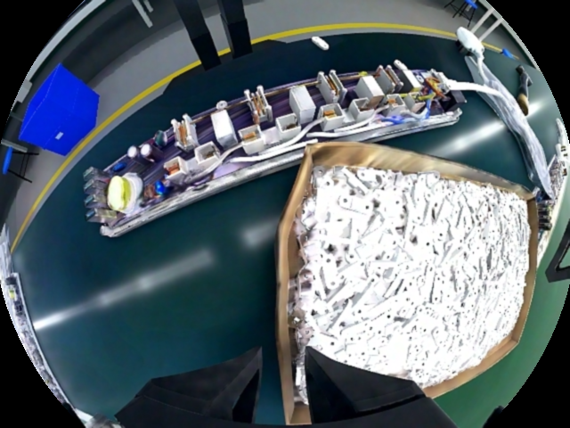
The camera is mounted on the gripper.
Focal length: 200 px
From the camera, how far is the white cord at 457,86?
a. 0.120 m b. 0.077 m

a

Please tell me the depth of the white clip at 354,203 as seen from the camera.
a. 0.212 m b. 0.108 m

b

As seen in the photo, which lies farther from the camera: the point at 362,135 or the shallow open-top box at 323,153?
a. the shallow open-top box at 323,153 b. the point at 362,135

b

Not the pixel distance, the real one: how far is the white clip at 354,203 from the point at 446,87?
a. 0.160 m b. 0.316 m

a

